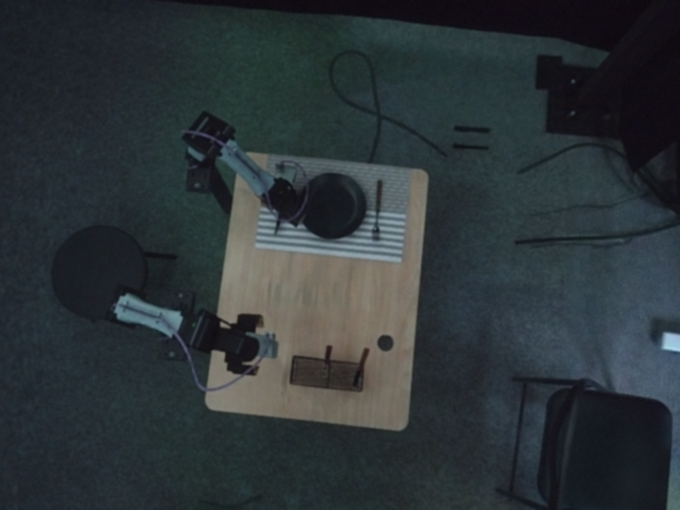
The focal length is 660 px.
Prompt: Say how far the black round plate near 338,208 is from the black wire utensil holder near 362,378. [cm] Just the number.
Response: 53

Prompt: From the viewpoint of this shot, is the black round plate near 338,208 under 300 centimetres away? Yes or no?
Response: Yes.

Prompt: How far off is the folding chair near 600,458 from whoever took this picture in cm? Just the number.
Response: 207

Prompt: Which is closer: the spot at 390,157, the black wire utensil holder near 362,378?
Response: black wire utensil holder near 362,378

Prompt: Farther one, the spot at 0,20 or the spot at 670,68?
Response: spot at 0,20

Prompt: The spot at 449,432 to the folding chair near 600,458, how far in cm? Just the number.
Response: 59

